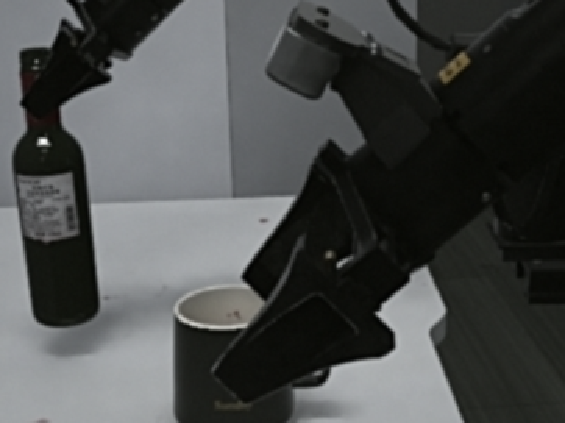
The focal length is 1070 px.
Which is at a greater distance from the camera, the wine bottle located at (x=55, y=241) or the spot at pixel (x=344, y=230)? the wine bottle located at (x=55, y=241)
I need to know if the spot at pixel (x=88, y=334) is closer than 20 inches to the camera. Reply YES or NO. NO
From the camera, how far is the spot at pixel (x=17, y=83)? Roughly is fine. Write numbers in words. fifty-three inches
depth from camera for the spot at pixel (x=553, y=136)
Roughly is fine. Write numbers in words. seventeen inches
